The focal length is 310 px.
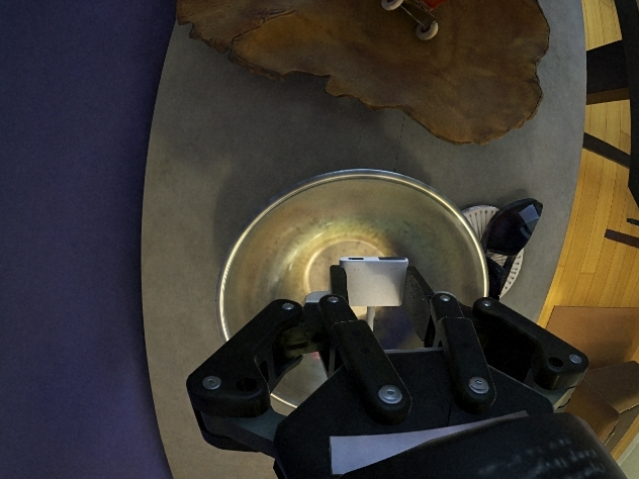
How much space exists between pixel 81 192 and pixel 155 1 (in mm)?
185

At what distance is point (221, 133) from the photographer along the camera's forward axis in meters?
0.24

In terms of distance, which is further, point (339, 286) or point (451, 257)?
point (451, 257)

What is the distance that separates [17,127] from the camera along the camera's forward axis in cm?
10.1

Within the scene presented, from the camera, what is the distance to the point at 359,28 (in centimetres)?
20.9

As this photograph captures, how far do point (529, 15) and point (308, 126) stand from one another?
9.01 inches

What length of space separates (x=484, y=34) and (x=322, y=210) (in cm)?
21.6

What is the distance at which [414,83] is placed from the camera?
0.21m

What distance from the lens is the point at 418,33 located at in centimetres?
20.7

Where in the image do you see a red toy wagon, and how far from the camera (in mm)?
[430,30], 197 mm

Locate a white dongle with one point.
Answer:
[366, 281]

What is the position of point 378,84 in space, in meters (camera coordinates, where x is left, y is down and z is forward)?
(-0.043, -0.113, 0.201)

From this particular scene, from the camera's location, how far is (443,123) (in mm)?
202

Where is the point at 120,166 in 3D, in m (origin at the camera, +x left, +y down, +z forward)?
(0.172, -0.063, 0.221)

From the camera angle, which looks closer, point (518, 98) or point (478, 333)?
point (478, 333)

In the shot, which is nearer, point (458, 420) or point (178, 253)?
point (458, 420)

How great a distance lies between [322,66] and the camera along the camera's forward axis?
19.4 centimetres

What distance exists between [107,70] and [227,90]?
4.13 inches

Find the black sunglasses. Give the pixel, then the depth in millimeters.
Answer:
[511, 236], 229 millimeters

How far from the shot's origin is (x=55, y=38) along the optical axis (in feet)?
0.34
